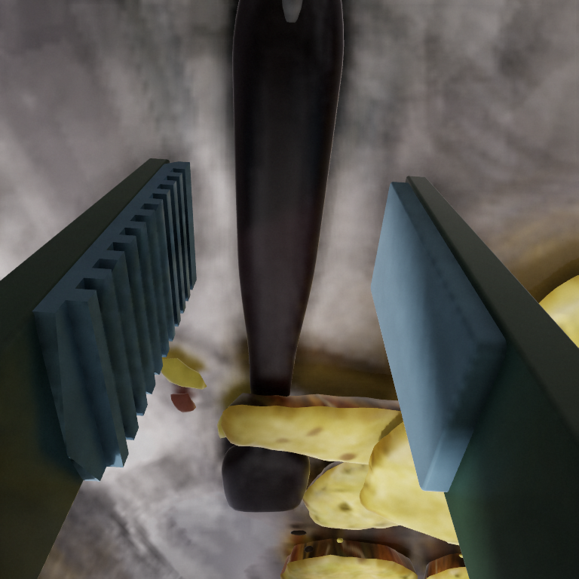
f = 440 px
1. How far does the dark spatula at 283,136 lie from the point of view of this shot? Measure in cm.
8.3 cm
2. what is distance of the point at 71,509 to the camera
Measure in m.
0.161 m
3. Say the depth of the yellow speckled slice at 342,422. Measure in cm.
13.8 cm
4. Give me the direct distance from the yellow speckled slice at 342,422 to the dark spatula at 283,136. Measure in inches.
3.6 in
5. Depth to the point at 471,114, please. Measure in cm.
8.7 cm
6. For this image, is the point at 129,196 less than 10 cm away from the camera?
Yep
